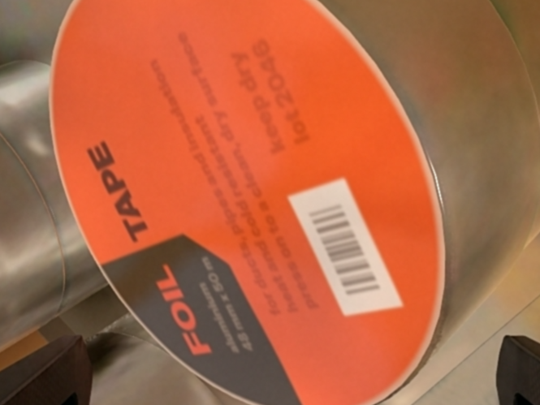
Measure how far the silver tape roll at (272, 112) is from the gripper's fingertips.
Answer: 56 mm
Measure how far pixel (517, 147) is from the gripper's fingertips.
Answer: 71 mm
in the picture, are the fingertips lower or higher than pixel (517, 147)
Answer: lower
